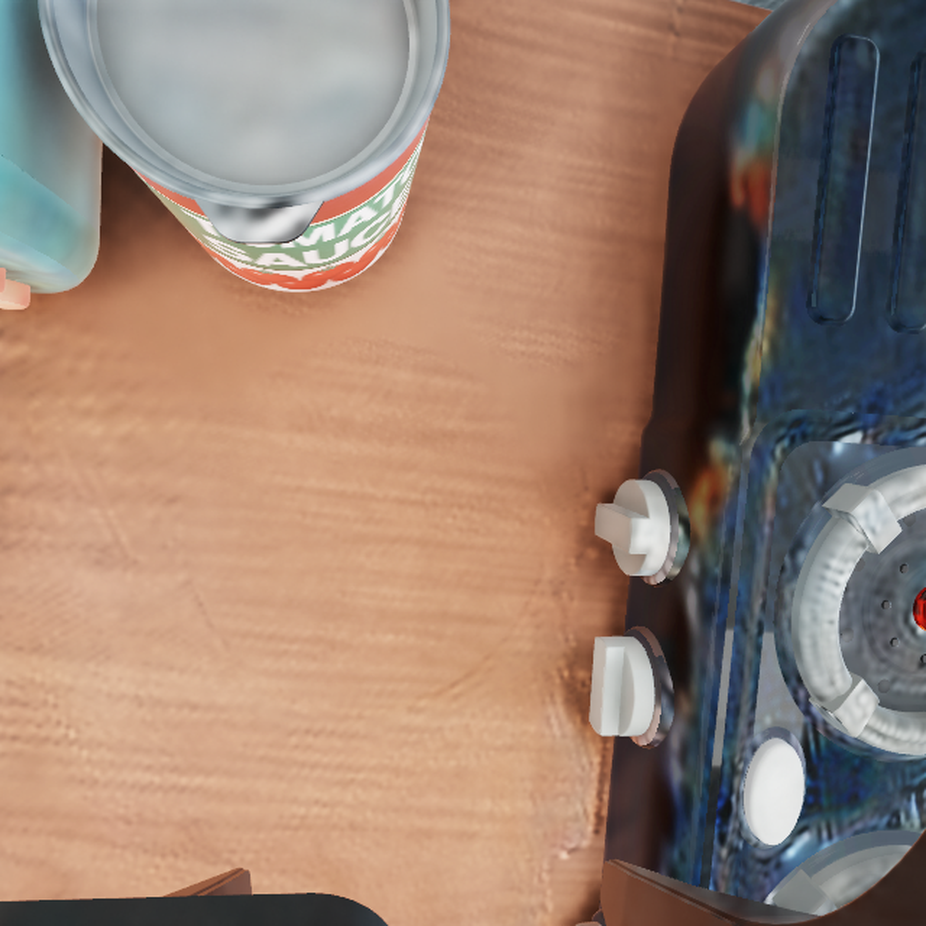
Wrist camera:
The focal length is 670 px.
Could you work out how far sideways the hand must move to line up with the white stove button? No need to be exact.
right 9 centimetres

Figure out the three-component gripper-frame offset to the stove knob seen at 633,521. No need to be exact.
right 6 centimetres / up 6 centimetres / forward 6 centimetres

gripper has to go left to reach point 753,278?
no

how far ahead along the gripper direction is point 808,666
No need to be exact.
4 centimetres

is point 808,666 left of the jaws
no

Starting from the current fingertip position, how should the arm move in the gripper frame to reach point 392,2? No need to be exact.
left 0 centimetres / up 17 centimetres / forward 3 centimetres

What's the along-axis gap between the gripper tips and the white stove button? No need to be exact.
3 centimetres

